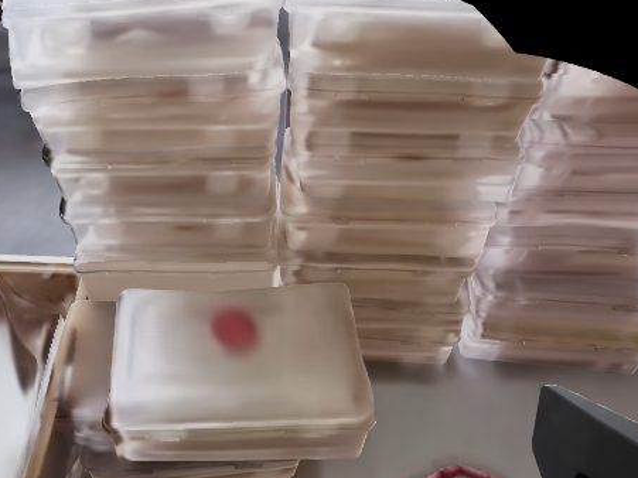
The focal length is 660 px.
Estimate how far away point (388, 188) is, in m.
0.301
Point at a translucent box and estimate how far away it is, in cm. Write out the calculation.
Position in the image: (269, 398)
Opposite edges: (110, 374), (366, 370)
Span in the image = sqrt((366 - 110)**2 + (374 - 370)**2) = 256 px
True span ~ 10.6 cm
Distance from the camera = focal length * true span / span in the image = 660 * 10.6 / 256 = 27.3 cm
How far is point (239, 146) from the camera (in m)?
0.295
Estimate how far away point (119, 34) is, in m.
0.245
